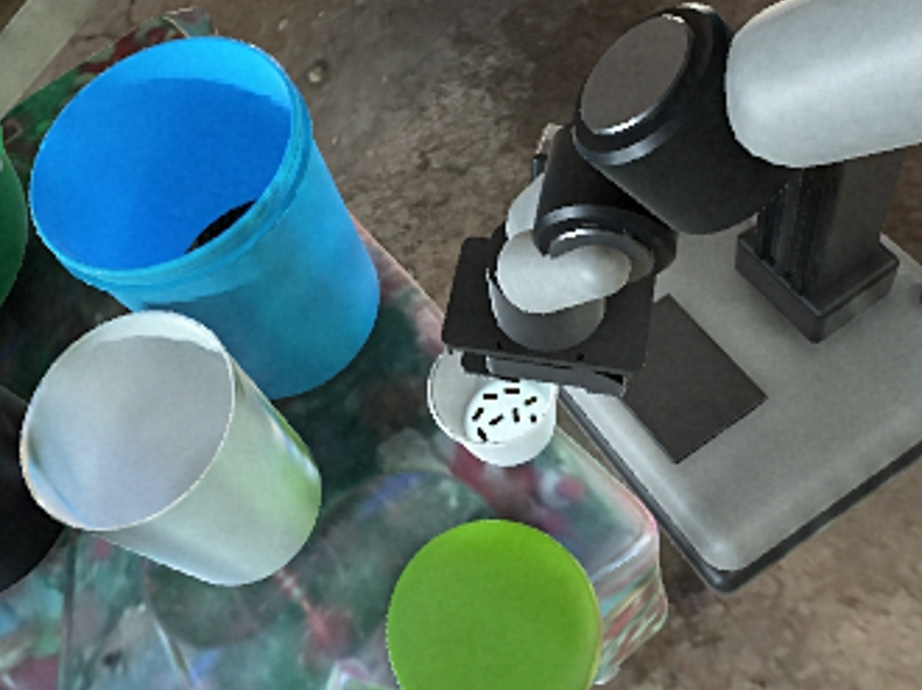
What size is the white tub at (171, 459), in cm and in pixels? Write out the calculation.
True span: about 19.9 cm
Edges: (61, 355), (276, 569)
Span in the image = sqrt((276 - 61)^2 + (569 - 355)^2) = 303 px
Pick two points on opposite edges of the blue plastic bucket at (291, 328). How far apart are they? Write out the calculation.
True span: about 25.5 cm
Edges: (71, 100), (379, 298)
Span in the image = sqrt((379 - 71)^2 + (298 - 100)^2) = 366 px
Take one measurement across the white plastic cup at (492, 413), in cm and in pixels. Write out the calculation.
True span: about 8.9 cm
Edges: (428, 391), (552, 434)
Span in the image = sqrt((552 - 428)^2 + (434 - 391)^2) = 131 px
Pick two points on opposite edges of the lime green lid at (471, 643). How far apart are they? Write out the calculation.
True span: about 13.6 cm
Edges: (397, 681), (592, 583)
Span in the image = sqrt((592 - 397)^2 + (681 - 583)^2) = 218 px
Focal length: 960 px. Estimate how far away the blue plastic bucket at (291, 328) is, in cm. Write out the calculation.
Depth = focal length * true span / span in the image = 960 * 25.5 / 366 = 66.9 cm
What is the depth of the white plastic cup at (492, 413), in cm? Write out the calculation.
Depth = focal length * true span / span in the image = 960 * 8.9 / 131 = 65.2 cm
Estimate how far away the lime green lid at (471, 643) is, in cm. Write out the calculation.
Depth = focal length * true span / span in the image = 960 * 13.6 / 218 = 59.9 cm
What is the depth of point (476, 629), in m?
0.602
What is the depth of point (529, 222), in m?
0.432
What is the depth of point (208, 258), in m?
0.552
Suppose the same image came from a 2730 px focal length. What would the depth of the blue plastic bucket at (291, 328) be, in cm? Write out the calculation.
Depth = focal length * true span / span in the image = 2730 * 25.5 / 366 = 190.2 cm
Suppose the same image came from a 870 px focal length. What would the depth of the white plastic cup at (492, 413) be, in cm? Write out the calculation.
Depth = focal length * true span / span in the image = 870 * 8.9 / 131 = 59.1 cm
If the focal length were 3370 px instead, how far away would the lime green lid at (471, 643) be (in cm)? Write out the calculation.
Depth = focal length * true span / span in the image = 3370 * 13.6 / 218 = 210.2 cm
